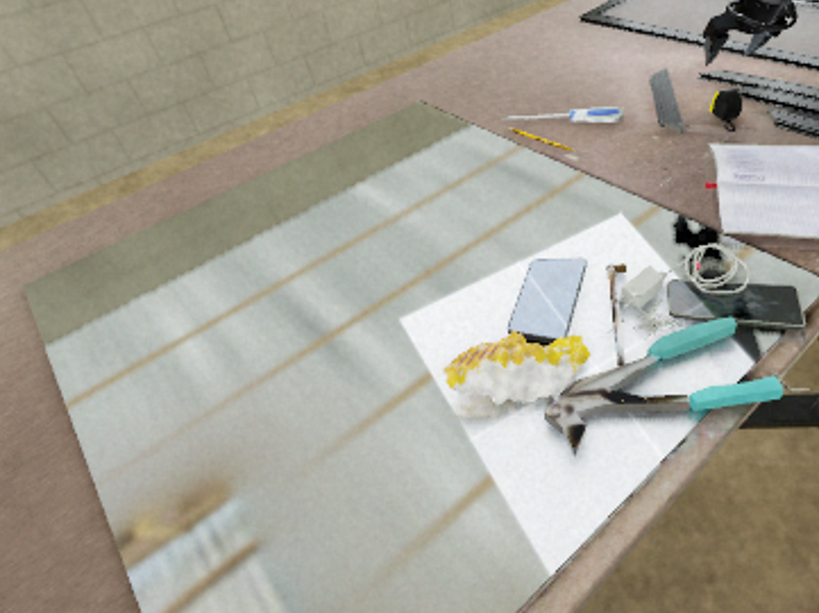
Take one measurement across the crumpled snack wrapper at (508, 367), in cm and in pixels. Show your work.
True span ≈ 17.5 cm
Endpoints: (444, 367), (580, 367)
Span in the image = 580 − 444 = 136 px
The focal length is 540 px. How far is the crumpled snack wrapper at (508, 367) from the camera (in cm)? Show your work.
Distance from the camera = focal length × true span / span in the image = 540 × 17.5 / 136 = 69.5 cm
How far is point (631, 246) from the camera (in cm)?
87.4
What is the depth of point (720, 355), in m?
0.704
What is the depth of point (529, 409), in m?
0.677
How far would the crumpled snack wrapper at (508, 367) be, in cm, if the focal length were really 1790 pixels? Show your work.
Distance from the camera = focal length × true span / span in the image = 1790 × 17.5 / 136 = 230.3 cm
